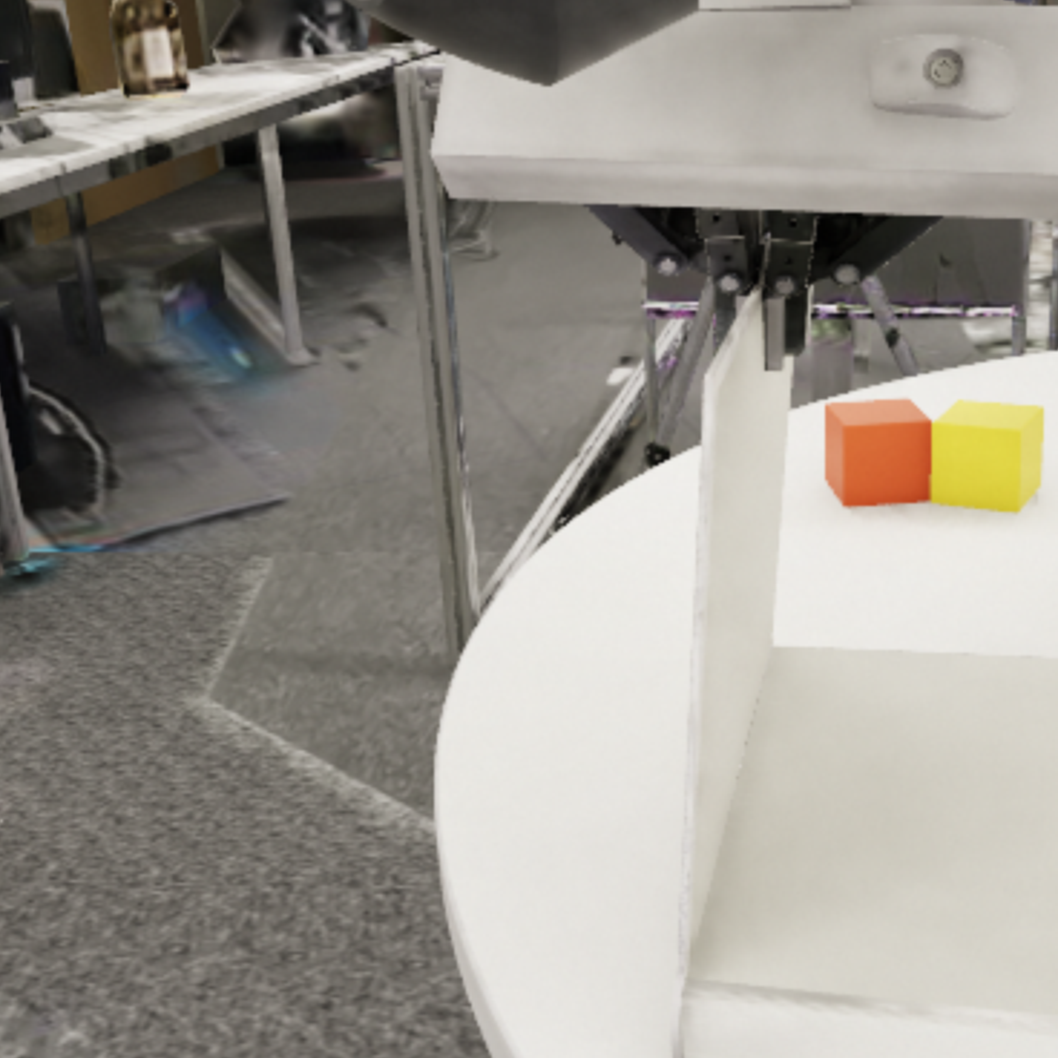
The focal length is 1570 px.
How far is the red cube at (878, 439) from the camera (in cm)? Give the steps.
True size ≈ 6.5 cm
Edge pixels: (878, 399), (878, 506)
Size in pixels = 506 − 399 = 107 px
Depth = focal length × true size / size in pixels = 1570 × 6.5 / 107 = 95.4 cm
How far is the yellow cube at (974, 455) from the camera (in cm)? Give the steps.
True size ≈ 6.6 cm
Edge pixels: (932, 452), (1043, 460)
Size in pixels = √((1043 − 932)² + (460 − 452)²) = 111 px
Depth = focal length × true size / size in pixels = 1570 × 6.6 / 111 = 93.4 cm
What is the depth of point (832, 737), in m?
0.584
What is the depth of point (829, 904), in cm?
48.6
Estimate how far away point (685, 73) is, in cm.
32.6
